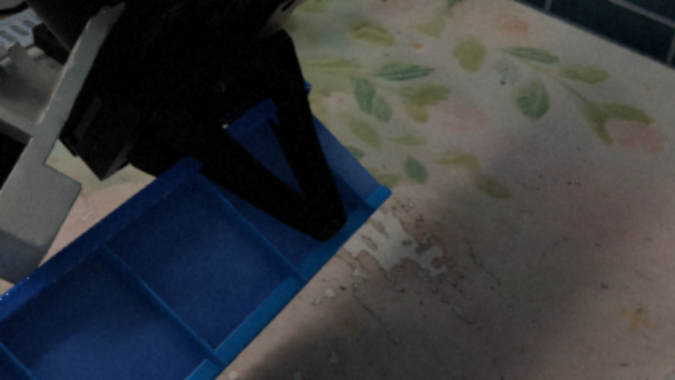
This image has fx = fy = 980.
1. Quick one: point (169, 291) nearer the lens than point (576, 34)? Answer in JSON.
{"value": true}
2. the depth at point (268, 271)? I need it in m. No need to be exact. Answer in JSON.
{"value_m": 0.35}
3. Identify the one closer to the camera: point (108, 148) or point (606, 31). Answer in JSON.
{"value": "point (108, 148)"}
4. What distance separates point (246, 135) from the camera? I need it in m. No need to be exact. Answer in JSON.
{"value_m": 0.37}
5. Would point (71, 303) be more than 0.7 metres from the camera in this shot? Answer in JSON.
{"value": false}
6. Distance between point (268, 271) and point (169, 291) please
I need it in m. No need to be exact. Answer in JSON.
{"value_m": 0.04}
